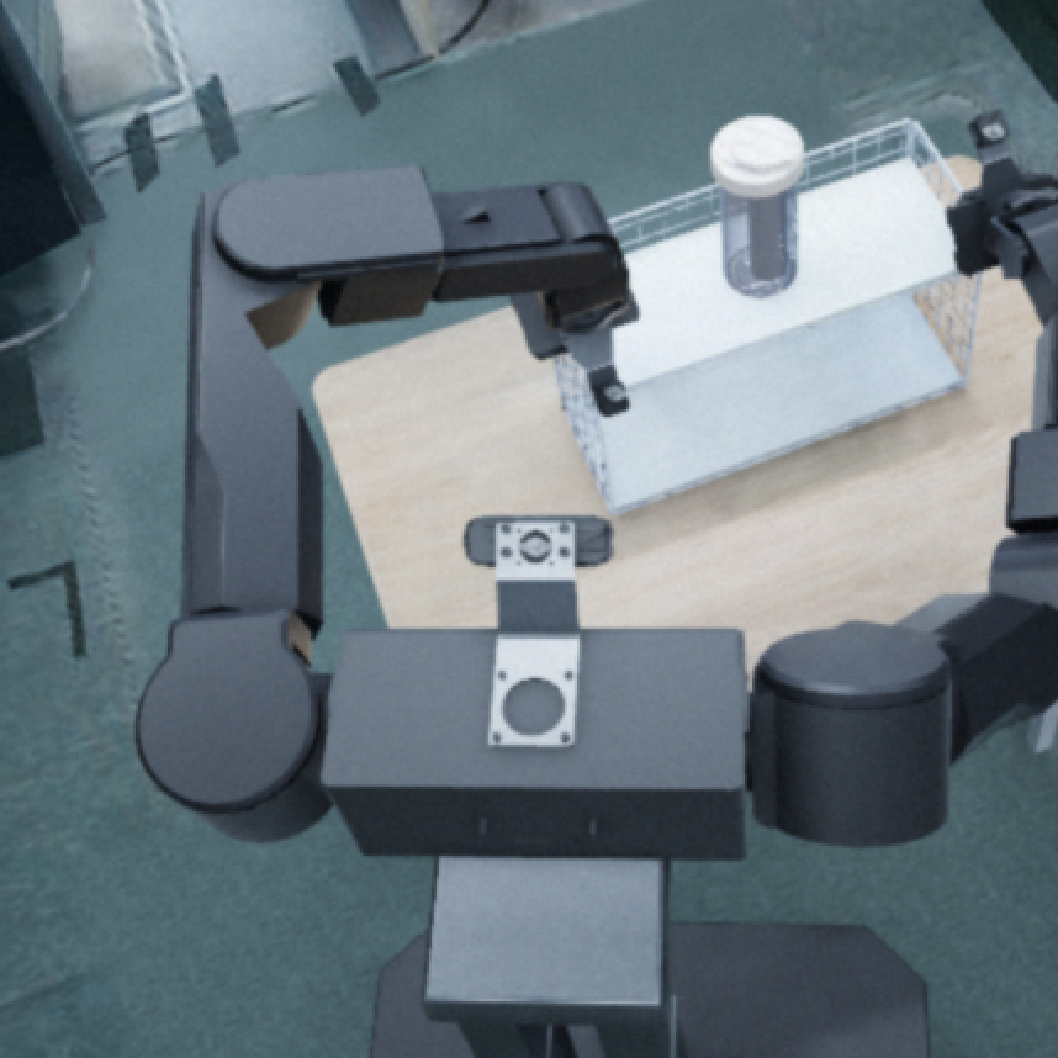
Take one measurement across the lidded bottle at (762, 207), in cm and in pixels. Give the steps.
Actual size ≈ 7.0 cm
Endpoints: (720, 207), (798, 207)
Size in the image = 798 - 720 = 78 px
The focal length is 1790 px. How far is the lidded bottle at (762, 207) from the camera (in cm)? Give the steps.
Distance = focal length * actual size / size in the image = 1790 * 7.0 / 78 = 160.6 cm
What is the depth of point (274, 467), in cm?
123.2
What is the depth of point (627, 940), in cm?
114.6
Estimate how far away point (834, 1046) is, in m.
1.916
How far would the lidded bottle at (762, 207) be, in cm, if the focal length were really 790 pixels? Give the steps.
Distance = focal length * actual size / size in the image = 790 * 7.0 / 78 = 70.9 cm
